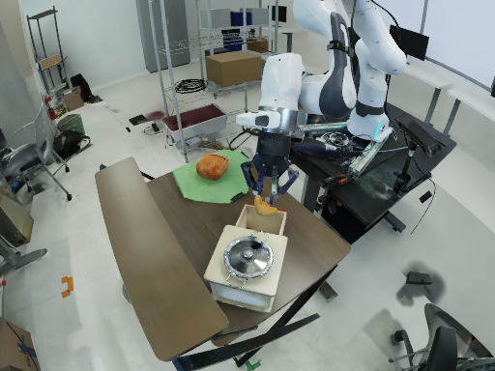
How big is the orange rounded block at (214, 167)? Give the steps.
Physical size ≈ 10.1 cm
Opposite edges: (198, 161), (225, 171)
Size in pixels = √((225 - 198)² + (171 - 161)²) = 29 px
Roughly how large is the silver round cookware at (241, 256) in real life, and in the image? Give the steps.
Physical size ≈ 9.7 cm
Opposite edges: (223, 256), (272, 256)
Size in pixels = 272 - 223 = 49 px
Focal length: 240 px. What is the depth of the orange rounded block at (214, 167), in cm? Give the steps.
Depth = focal length · physical size / size in pixels = 240 · 10.1 / 29 = 83.6 cm
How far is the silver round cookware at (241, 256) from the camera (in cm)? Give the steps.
Depth = focal length · physical size / size in pixels = 240 · 9.7 / 49 = 47.5 cm
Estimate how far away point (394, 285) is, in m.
1.204
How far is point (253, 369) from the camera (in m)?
0.931
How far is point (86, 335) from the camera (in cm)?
98.0
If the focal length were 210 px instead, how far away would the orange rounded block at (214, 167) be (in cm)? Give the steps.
Depth = focal length · physical size / size in pixels = 210 · 10.1 / 29 = 73.1 cm
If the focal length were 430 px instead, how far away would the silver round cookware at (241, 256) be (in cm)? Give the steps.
Depth = focal length · physical size / size in pixels = 430 · 9.7 / 49 = 85.1 cm
